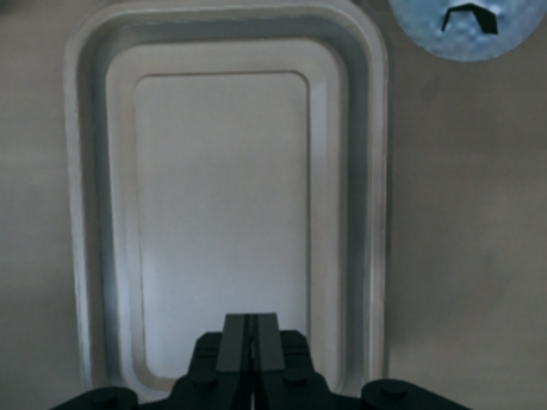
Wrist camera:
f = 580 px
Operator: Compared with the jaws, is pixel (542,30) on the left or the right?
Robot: right
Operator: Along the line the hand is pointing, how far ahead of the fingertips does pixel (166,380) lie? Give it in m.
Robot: approximately 0.074 m
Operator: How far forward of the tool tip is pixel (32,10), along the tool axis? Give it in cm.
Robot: approximately 15.3 cm
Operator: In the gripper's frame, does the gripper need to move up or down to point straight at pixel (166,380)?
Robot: down
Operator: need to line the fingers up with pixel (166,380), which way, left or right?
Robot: left
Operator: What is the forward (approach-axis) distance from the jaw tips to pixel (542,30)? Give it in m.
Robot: approximately 0.135 m
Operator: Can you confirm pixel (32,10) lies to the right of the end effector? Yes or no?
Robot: no
